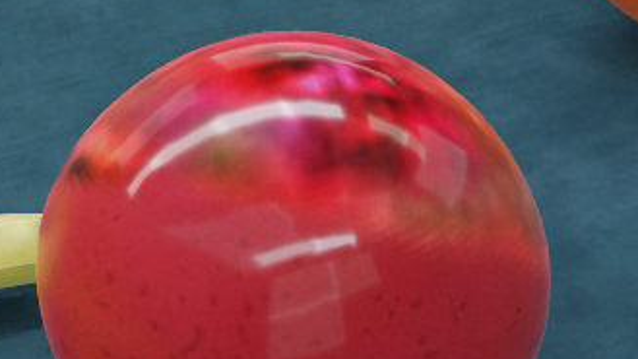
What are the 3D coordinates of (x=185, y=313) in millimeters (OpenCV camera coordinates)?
(-19, 19, 480)

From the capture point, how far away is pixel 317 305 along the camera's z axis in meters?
0.476

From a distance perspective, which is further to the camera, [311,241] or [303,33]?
[303,33]

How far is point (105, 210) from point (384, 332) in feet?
0.149

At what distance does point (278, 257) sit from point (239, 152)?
17 millimetres

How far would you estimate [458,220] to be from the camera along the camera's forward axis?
1.596 ft

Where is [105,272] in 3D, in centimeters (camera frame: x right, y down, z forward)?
(-3.1, 1.4, 48.6)

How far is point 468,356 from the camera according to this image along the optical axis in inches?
19.21

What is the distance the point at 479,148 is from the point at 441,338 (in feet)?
0.104

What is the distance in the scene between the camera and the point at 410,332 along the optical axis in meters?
0.480

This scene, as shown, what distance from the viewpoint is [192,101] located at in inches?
19.34

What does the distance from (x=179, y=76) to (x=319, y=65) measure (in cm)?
2.2

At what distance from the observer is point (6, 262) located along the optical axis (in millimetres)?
589

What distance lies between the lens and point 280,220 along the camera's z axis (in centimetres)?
47.7

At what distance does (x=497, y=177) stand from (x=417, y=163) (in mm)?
17

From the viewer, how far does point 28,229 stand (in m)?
0.590

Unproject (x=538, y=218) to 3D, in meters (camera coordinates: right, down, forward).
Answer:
(0.033, 0.006, 0.508)

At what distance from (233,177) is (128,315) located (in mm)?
25

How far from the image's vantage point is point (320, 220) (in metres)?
0.477
